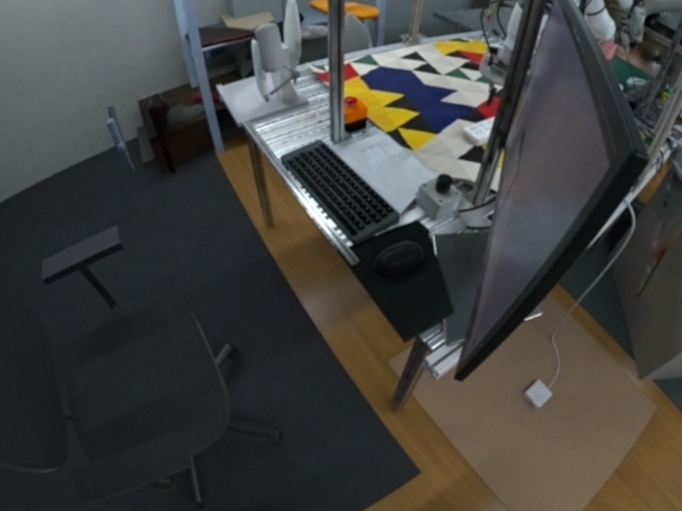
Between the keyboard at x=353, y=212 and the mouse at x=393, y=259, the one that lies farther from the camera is the keyboard.
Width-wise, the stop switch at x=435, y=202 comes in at 9.6cm.
